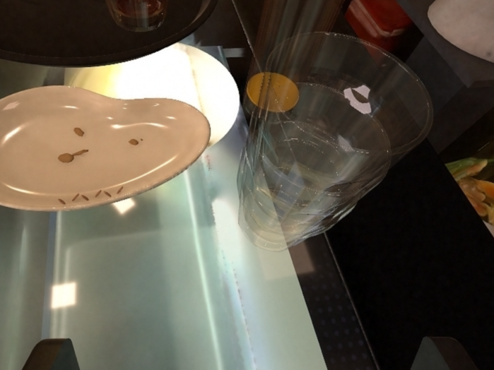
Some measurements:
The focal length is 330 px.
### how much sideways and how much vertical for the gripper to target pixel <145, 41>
4.0 inches to the left / 2.0 inches up

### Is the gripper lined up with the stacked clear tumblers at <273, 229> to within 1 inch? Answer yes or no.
no

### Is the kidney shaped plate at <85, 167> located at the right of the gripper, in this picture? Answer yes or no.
no

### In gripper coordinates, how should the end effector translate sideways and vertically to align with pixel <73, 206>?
4.6 inches to the left / 1.7 inches down

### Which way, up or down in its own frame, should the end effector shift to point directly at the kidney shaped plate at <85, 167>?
down

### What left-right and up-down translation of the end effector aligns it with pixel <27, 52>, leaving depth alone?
8.5 inches to the left / 1.7 inches up

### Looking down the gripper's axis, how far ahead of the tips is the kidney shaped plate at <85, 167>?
6.8 inches

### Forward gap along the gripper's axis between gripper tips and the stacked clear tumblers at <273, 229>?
4.1 inches

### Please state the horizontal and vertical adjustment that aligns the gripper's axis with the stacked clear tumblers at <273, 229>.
0.9 inches to the right / 1.8 inches down

